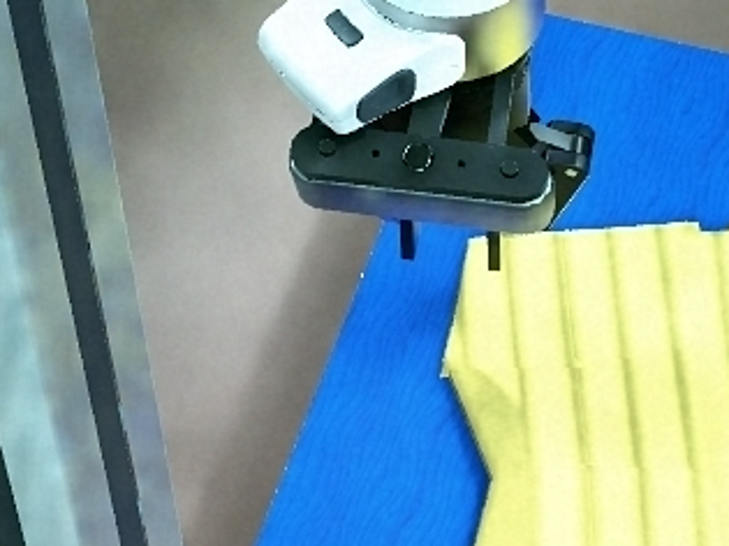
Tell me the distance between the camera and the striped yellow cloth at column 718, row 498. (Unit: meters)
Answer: Its depth is about 1.58 metres.
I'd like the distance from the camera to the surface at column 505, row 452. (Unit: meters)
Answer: Its depth is about 1.60 metres.
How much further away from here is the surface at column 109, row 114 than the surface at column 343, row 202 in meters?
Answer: Just about 0.41 metres.
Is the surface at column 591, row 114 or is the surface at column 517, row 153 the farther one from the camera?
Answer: Looks like the surface at column 591, row 114.
